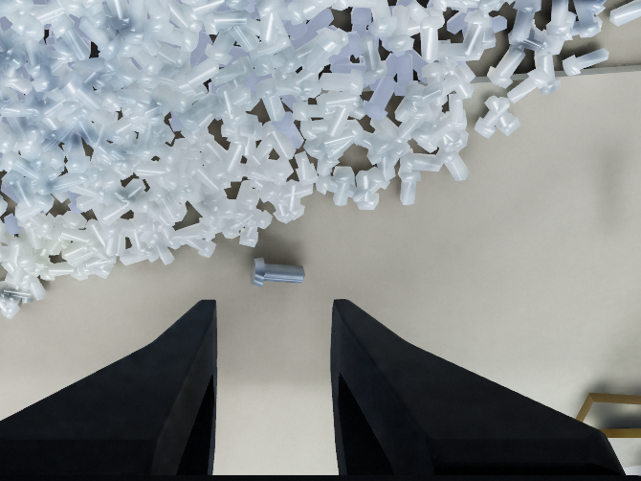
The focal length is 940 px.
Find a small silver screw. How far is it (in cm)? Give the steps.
Pixel: (267, 274)
Edge pixels: (250, 270), (302, 280)
Apparent size = √((302 − 250)² + (280 − 270)²) = 53 px
Real size ≈ 1.0 cm
Depth = focal length × real size ÷ apparent size = 940 × 1.0 ÷ 53 = 17.7 cm
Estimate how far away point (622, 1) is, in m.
0.162
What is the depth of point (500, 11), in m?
0.163
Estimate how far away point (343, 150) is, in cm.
16.7
